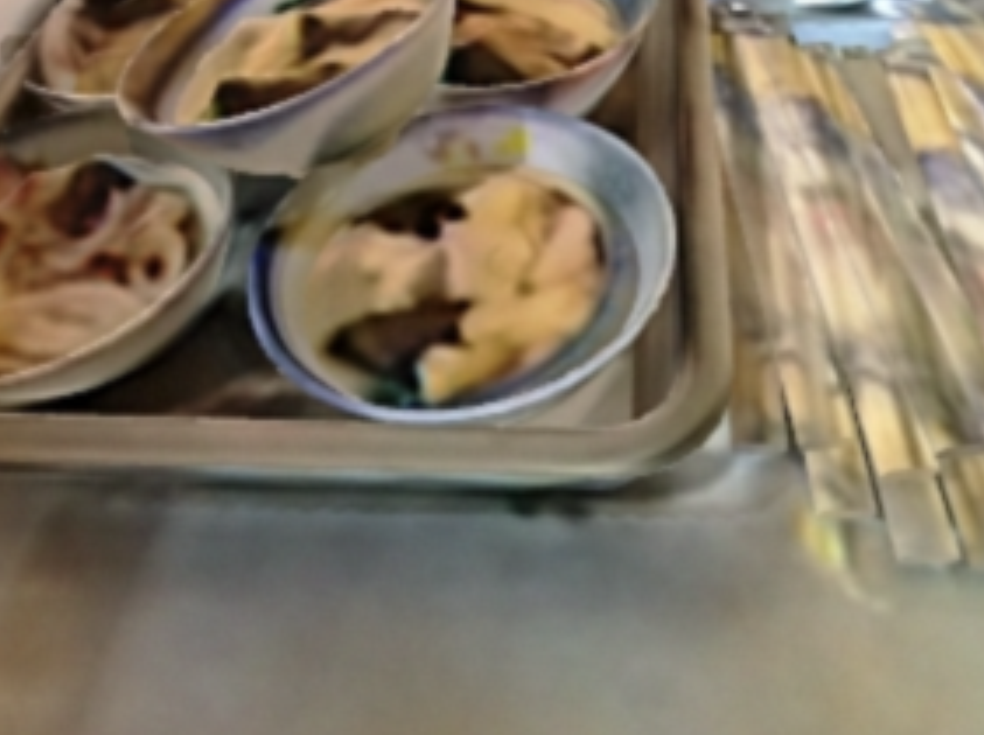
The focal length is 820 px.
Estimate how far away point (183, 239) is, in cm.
28.3
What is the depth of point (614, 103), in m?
0.38
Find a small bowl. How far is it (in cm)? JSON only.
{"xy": [341, 15], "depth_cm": 29.6}
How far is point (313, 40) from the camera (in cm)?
28.4
